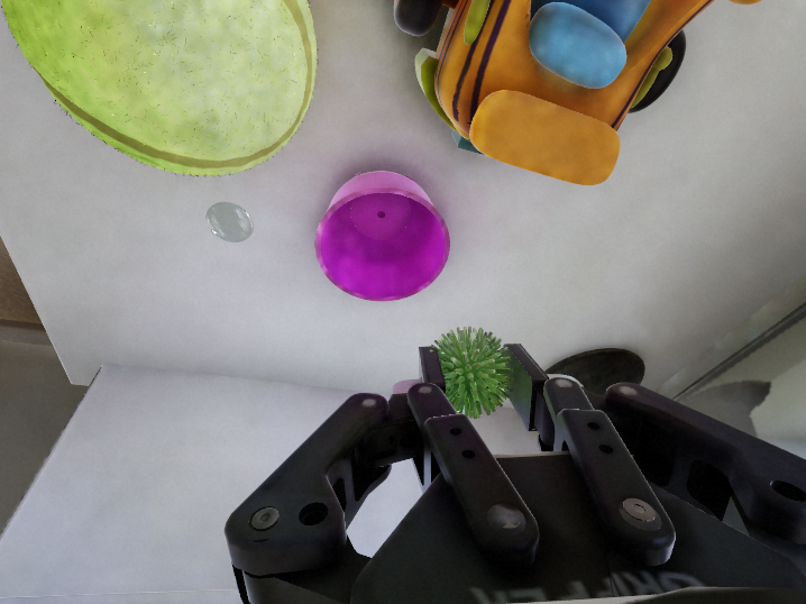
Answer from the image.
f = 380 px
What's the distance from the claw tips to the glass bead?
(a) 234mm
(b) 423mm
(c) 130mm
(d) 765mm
(c)
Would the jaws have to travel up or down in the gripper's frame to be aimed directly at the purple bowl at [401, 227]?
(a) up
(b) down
(a)
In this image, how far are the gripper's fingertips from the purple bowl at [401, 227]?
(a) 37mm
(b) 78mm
(b)
